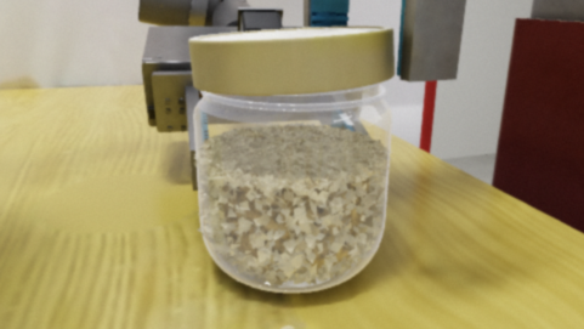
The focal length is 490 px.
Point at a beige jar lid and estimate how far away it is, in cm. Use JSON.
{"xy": [322, 67], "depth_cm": 16.3}
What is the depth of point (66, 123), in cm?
46.2
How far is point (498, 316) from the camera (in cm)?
19.4
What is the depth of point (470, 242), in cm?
25.3
